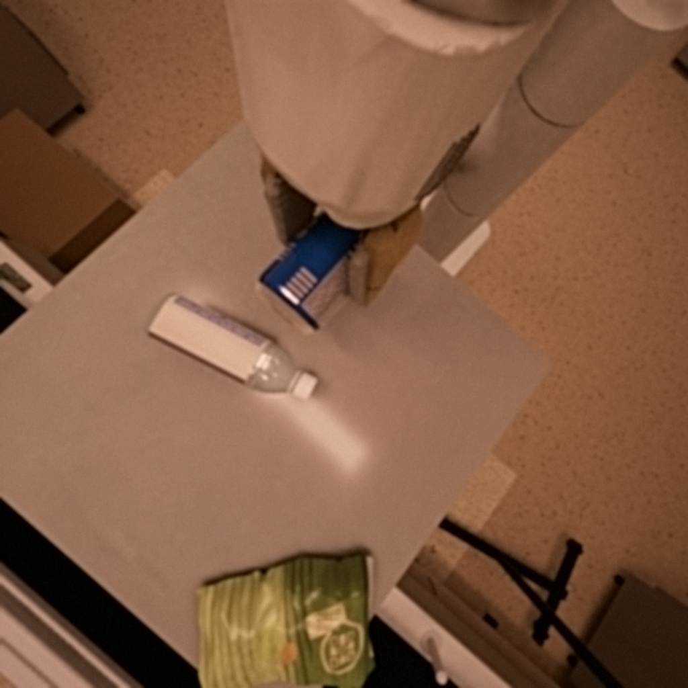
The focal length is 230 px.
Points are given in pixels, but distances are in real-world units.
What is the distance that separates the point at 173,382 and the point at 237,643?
29.4 centimetres

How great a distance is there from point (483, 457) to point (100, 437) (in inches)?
19.77

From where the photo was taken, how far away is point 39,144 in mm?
923

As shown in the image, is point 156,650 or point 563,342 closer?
point 156,650

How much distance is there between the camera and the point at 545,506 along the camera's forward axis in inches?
47.57

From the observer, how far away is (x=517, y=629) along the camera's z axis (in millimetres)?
1140

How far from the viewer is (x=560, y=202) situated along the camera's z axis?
1.386 metres

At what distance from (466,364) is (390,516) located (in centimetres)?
23.2

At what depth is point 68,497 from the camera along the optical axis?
0.909 ft

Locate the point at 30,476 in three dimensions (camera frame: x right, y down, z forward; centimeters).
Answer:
(-37.7, 16.0, 27.6)

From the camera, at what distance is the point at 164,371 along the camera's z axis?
0.299 meters

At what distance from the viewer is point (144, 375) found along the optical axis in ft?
0.973

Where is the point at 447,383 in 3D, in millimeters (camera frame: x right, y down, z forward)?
(148, 57, 327)

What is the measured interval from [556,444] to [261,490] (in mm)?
1619

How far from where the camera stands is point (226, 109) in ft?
4.177

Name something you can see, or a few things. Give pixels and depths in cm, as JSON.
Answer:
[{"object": "clear plastic bottle", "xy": [197, 333], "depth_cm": 24.9}, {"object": "green chip bag", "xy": [282, 630], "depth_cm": 24.8}]

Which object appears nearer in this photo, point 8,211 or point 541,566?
point 8,211

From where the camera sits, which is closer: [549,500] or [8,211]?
[8,211]
